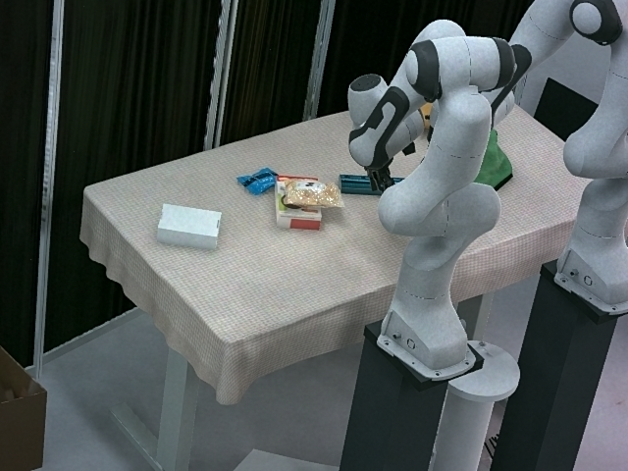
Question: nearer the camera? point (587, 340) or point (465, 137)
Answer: point (465, 137)

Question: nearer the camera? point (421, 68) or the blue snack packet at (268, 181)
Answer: point (421, 68)

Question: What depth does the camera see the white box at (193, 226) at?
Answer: Around 4.32 metres.

